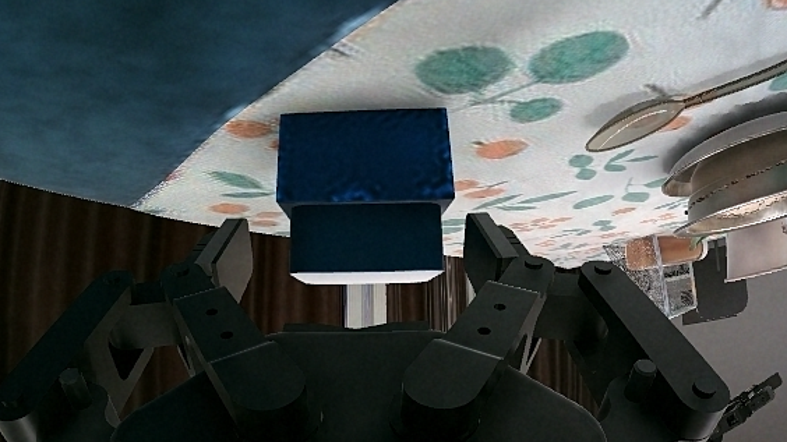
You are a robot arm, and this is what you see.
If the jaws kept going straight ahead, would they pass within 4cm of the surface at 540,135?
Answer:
nope
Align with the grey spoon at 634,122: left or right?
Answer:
right
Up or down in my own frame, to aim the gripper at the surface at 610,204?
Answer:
down
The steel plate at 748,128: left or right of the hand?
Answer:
right
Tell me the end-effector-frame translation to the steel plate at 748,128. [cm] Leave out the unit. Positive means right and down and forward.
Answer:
[+19.4, -4.3, +1.4]
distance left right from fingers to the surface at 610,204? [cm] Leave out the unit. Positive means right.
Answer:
+21.3
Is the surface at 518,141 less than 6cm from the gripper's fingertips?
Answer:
nope
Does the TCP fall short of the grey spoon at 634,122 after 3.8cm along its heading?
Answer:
nope
